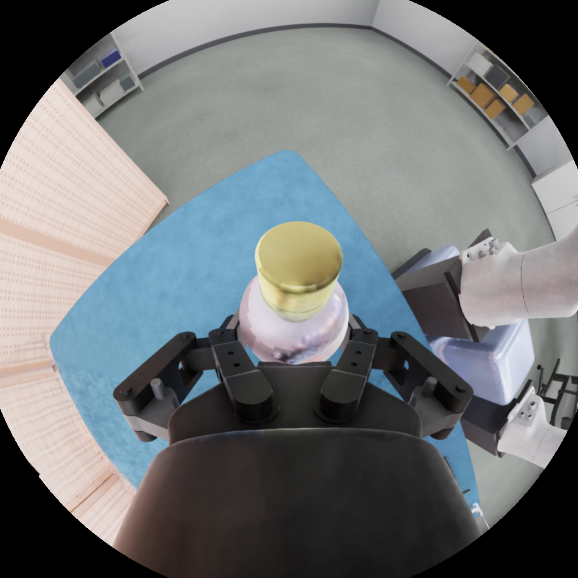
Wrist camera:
The distance between the lens and point (281, 345) is 10 cm.
From point (99, 430) to point (289, 336) it is 56 cm.
The vector from point (153, 438) to point (281, 345) has a length of 7 cm.
The estimated depth of point (246, 186) from the camera is 34 cm.
